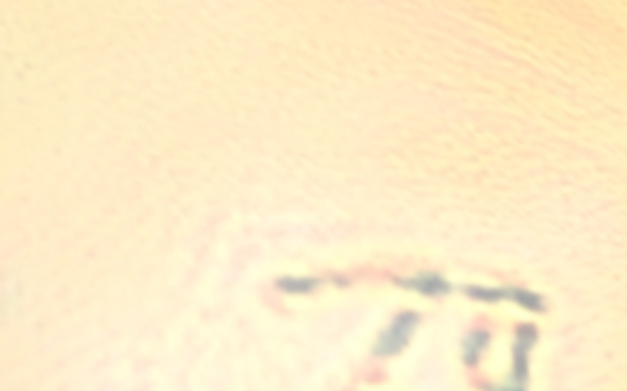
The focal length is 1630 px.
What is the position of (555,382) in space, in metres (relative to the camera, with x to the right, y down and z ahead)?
(0.046, 0.036, 0.314)

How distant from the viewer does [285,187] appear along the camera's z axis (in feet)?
1.071

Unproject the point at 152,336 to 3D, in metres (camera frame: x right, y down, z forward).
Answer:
(-0.030, 0.026, 0.304)

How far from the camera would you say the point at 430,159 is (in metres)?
0.336

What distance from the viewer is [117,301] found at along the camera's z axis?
0.307m

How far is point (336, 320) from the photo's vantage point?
0.313 m

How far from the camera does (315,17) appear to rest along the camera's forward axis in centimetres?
35.0

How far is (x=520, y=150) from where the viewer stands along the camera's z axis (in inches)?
13.43

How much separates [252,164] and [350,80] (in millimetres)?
31

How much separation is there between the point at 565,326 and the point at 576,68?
0.210 feet

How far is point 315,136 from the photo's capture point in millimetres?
334

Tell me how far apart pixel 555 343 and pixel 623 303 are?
1.8 centimetres

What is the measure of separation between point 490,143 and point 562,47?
3.3cm

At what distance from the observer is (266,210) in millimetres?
323

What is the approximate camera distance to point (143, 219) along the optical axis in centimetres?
31.7

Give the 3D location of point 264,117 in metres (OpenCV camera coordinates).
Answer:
(-0.010, -0.016, 0.334)
